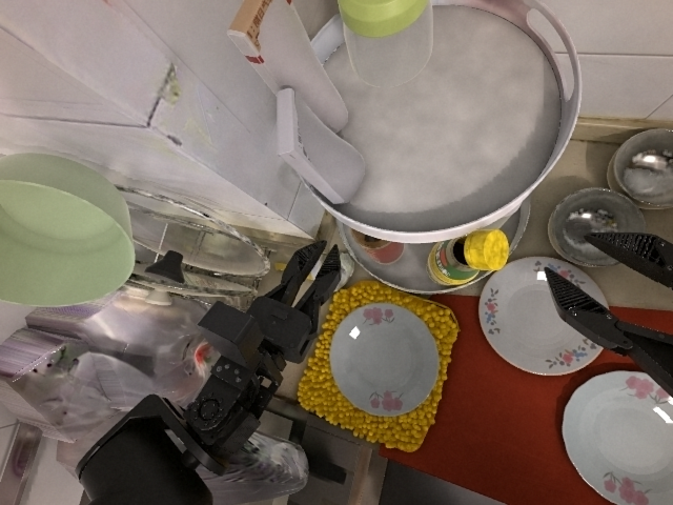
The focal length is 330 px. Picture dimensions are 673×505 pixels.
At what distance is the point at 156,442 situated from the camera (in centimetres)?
33.0

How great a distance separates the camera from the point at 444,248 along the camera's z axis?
0.33m

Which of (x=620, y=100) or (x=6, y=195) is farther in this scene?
(x=620, y=100)

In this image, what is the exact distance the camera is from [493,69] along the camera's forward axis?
29.9cm

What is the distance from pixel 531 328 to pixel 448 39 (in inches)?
16.12

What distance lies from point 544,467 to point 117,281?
2.008ft

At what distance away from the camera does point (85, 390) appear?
49.1 cm

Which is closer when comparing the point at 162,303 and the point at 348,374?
the point at 162,303

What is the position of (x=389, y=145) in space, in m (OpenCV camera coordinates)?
(0.050, -0.101, 0.312)

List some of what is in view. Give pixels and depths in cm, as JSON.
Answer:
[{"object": "white container", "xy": [343, 164], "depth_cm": 26.8}, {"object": "glass pot lid", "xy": [228, 283], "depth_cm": 60.6}, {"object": "yellow chenille mat", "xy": [318, 385], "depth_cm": 54.2}, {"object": "white pink flower plate", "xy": [380, 352], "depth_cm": 53.6}]

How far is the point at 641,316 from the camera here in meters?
0.47

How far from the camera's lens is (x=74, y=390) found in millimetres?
478

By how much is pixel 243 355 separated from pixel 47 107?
23.3 centimetres

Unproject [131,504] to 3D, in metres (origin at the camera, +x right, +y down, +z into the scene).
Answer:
(-0.177, 0.217, 0.285)

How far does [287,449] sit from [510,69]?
588mm

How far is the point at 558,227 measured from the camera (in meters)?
0.50

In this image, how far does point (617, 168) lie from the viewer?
49.5 centimetres

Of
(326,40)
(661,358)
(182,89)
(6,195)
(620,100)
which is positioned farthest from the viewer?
(620,100)
